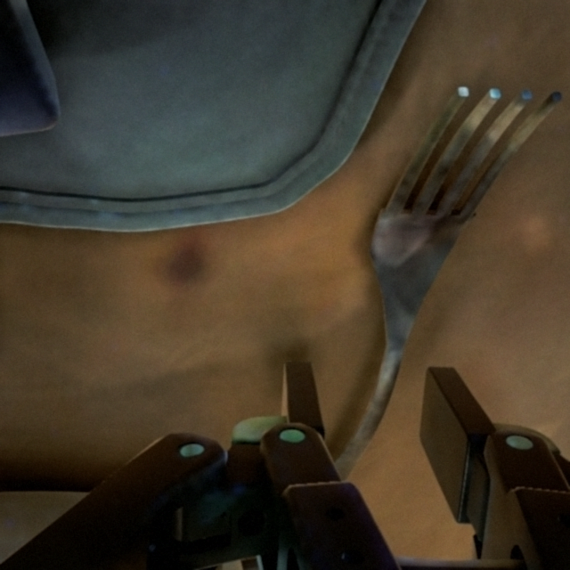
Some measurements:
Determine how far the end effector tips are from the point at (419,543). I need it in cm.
13 cm.
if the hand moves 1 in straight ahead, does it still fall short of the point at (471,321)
No.
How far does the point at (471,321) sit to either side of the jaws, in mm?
Right by 30 mm.
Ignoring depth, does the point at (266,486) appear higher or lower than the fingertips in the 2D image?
Lower.
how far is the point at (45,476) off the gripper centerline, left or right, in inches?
Left by 3 in.
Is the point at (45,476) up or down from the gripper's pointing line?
Down.
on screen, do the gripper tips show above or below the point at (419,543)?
Above.
